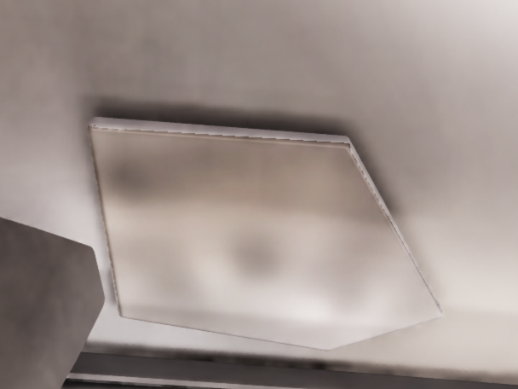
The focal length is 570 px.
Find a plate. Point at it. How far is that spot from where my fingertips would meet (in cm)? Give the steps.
Where the fingertips would meet: pixel (318, 271), depth ≈ 9.6 cm
Plate: pixel (277, 228), depth ≈ 11.0 cm
Ahead = object depth - fingertip depth = 11.0 - 9.6 = 1.4 cm
Right of the fingertips ≈ -0.8 cm
Down from the fingertips ≈ -0.6 cm
Straight-line distance = √(ahead² + right² + down²) = √(1.4² + (-0.8)² + (-0.6)²) = 1.7 cm
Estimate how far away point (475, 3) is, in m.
0.095
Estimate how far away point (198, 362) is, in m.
0.127
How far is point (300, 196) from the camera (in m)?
0.107
